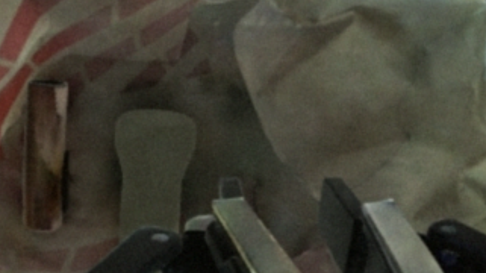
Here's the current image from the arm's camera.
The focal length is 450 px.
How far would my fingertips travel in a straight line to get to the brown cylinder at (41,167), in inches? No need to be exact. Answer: 6in
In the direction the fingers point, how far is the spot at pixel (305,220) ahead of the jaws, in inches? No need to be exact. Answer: 6in
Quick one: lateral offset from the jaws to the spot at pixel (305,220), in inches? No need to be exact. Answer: right by 2in
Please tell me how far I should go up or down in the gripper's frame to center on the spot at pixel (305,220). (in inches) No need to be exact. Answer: down by 4in
